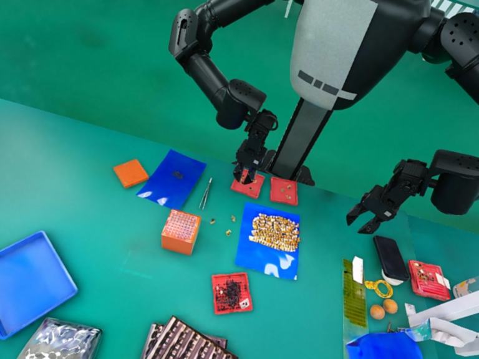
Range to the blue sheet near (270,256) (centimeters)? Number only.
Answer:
85.5
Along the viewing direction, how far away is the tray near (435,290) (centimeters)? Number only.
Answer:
86.5
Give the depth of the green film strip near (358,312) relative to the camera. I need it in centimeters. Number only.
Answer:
80.6
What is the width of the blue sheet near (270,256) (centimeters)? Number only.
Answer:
19.2
